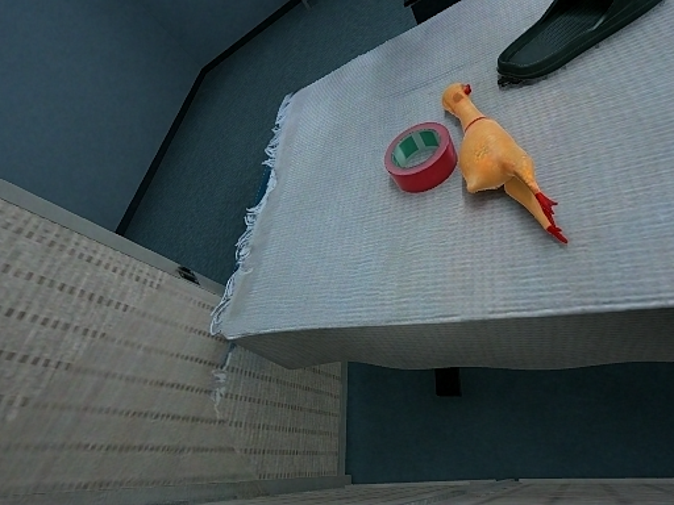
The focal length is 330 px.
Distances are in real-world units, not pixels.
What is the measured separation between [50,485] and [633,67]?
963 mm

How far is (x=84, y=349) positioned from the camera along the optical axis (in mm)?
541

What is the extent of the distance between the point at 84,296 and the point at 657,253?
777 mm

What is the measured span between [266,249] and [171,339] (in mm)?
271

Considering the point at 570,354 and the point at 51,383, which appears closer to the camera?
the point at 570,354

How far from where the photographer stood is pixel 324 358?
62.9 cm

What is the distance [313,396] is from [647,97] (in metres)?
0.975

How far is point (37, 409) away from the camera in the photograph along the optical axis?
1.554ft

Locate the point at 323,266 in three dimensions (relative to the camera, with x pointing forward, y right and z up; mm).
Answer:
(540, -23, -23)

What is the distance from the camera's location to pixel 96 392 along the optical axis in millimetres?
539

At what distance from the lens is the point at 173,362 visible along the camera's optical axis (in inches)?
25.99

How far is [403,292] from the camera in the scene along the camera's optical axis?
43.5cm

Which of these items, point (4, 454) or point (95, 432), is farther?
point (95, 432)

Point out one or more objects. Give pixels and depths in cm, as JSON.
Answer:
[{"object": "red tape roll", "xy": [394, 157], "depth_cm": 52.1}, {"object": "yellow rubber chicken", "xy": [483, 167], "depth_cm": 39.1}, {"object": "dark slipper", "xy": [581, 17], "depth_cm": 48.1}]

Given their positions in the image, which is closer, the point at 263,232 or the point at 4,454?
the point at 4,454

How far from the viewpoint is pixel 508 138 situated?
387 millimetres

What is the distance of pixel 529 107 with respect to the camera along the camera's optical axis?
47.2 cm

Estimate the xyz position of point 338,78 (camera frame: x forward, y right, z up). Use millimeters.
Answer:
(843, 5, 447)
